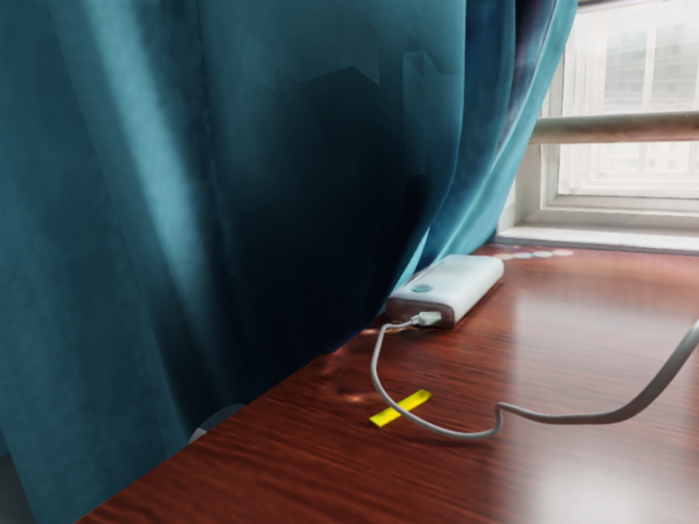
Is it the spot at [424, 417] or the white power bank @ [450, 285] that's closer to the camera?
Closer: the spot at [424, 417]

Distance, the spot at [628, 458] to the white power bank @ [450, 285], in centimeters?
Straight line: 23.7 centimetres.

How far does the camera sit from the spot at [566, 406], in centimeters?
31.5 centimetres, roughly.

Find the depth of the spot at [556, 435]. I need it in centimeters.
Maybe 28.9 centimetres.

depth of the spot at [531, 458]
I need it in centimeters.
Roughly 27.2 centimetres from the viewpoint.

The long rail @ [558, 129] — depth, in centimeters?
63.7 centimetres.

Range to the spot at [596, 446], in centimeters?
Estimated at 27.6 centimetres.

